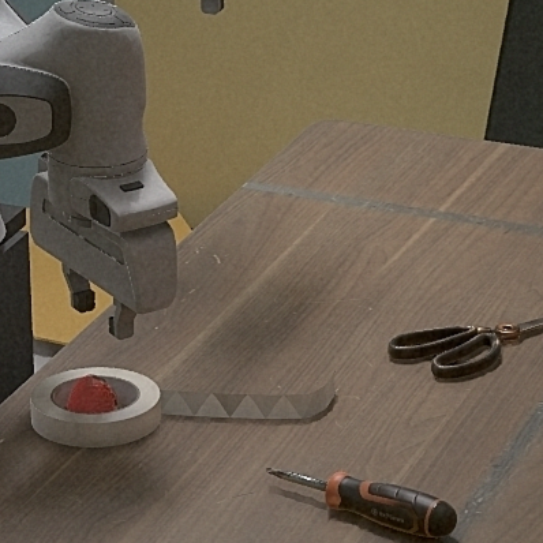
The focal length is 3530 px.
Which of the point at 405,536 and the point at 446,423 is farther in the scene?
the point at 446,423

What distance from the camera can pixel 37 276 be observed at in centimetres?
507.3

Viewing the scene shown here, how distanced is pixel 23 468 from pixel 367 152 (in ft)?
2.687

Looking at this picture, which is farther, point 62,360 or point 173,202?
point 62,360

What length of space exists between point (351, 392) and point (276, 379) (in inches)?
2.93

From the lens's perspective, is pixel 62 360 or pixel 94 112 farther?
pixel 62 360

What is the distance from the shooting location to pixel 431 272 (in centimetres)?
350.8

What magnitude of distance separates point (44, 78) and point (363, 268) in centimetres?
60.4

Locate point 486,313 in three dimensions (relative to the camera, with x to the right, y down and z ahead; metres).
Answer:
(0.208, 0.040, 3.416)

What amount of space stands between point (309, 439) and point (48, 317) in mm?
1812

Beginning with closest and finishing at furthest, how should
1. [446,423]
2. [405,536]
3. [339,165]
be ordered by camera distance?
[405,536], [446,423], [339,165]

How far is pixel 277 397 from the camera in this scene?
319.6cm

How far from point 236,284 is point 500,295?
0.260 metres

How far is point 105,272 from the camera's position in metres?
3.089

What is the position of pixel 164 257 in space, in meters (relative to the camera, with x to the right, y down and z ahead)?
(-0.092, -0.012, 3.048)

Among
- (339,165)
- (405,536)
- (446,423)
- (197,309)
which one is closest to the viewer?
(405,536)

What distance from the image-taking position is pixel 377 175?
374.5 centimetres

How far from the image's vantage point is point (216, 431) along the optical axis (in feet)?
10.437

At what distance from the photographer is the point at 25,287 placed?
362.8 cm

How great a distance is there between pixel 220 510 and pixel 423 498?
0.604 feet

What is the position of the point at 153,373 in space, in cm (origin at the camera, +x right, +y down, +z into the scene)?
(-11.0, 9.5, 329.7)

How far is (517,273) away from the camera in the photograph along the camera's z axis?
11.492 ft

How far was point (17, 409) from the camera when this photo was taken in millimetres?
3226
